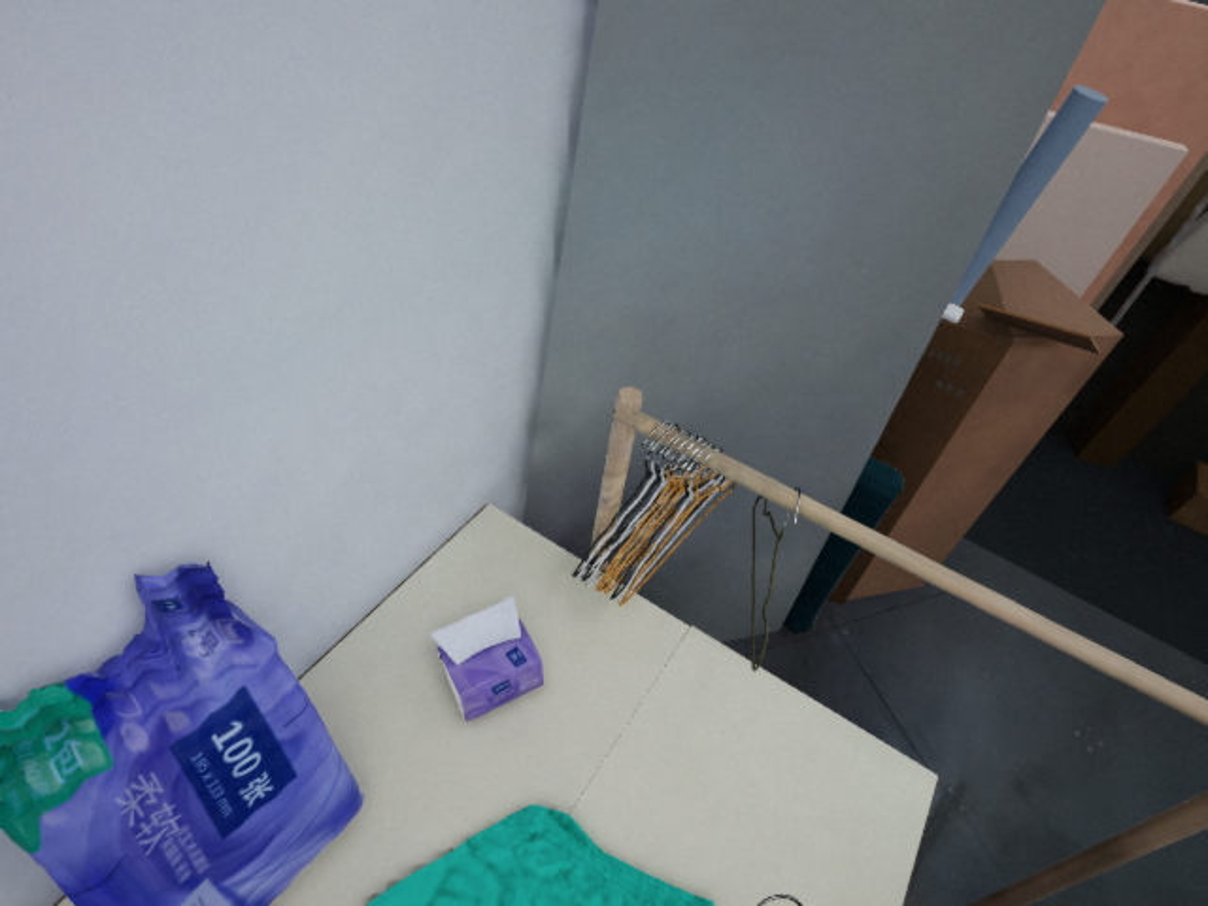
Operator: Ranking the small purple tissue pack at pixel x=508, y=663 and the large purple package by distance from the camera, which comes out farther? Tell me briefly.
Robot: The farther one is the small purple tissue pack.
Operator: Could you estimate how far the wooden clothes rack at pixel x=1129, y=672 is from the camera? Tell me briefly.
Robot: Maybe 752mm.
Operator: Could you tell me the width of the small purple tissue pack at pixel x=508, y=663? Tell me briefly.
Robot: It measures about 121mm.
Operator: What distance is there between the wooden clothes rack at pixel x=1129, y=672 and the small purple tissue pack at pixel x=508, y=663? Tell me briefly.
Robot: My estimate is 714mm.
